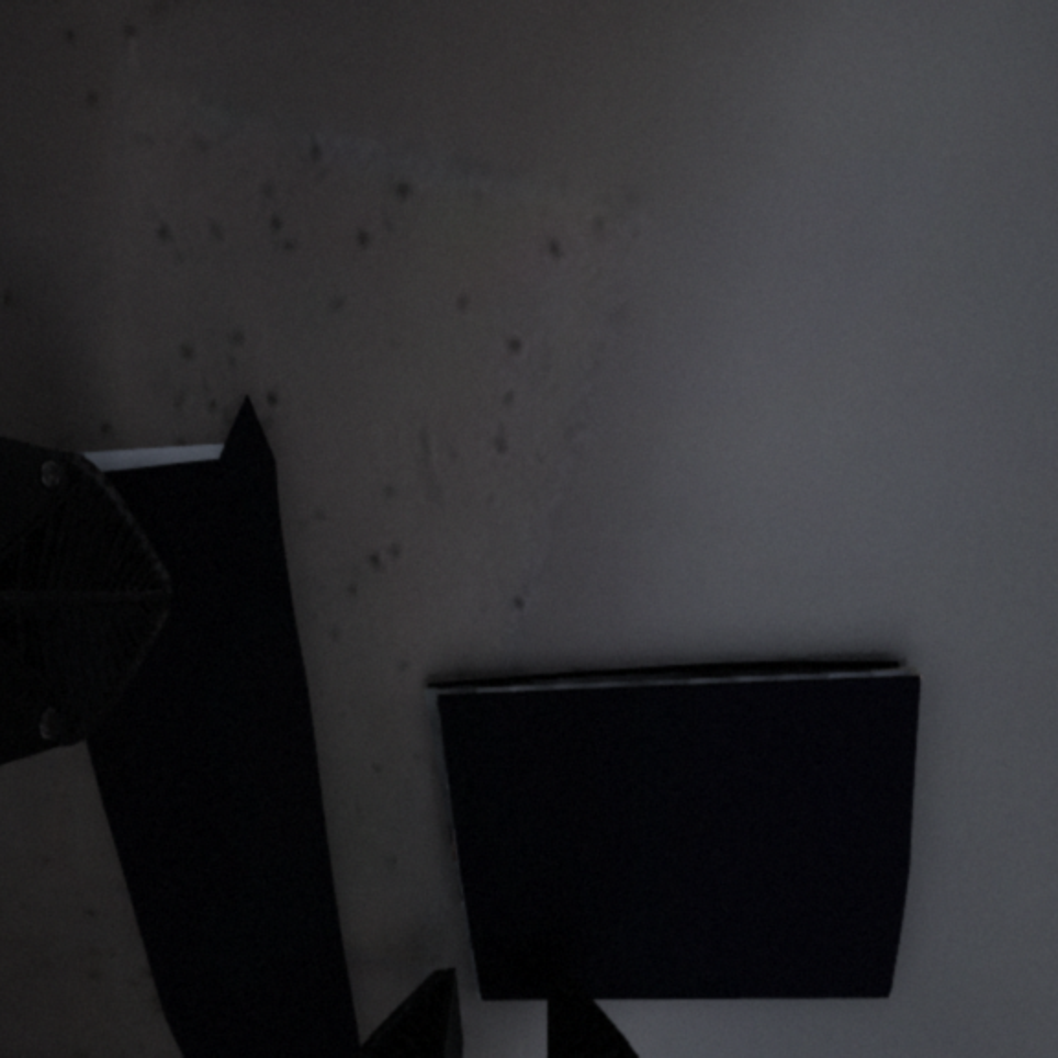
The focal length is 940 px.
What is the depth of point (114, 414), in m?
0.204
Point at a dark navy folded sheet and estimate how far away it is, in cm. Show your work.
Pixel: (638, 864)
Opposite edges: (450, 832), (910, 829)
Apparent size = √((910 − 450)² + (832 − 829)²) = 460 px
True size ≈ 10.5 cm
Distance from the camera = focal length × true size ÷ apparent size = 940 × 10.5 ÷ 460 = 21.5 cm
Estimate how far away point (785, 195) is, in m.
0.174
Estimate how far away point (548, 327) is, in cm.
18.8
